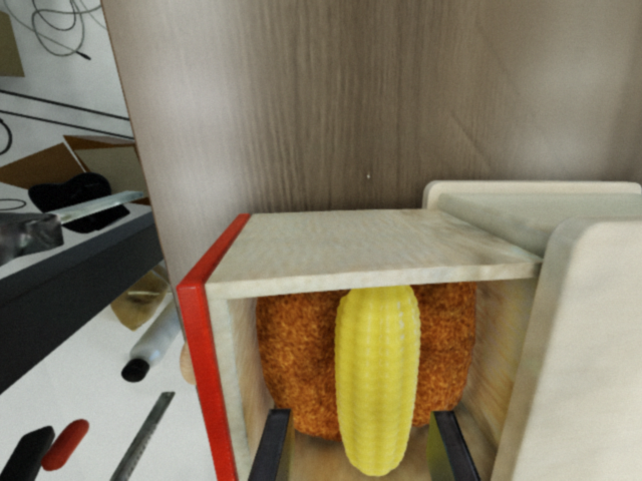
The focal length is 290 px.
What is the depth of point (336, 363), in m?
0.120
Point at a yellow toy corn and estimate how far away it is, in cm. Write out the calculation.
Pixel: (372, 419)
Endpoints: (336, 380), (417, 380)
Apparent span = 417 - 336 = 81 px
Real span ~ 3.3 cm
Depth = focal length * real span / apparent span = 290 * 3.3 / 81 = 11.8 cm
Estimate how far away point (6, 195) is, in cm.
74.7
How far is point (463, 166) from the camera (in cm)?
18.2
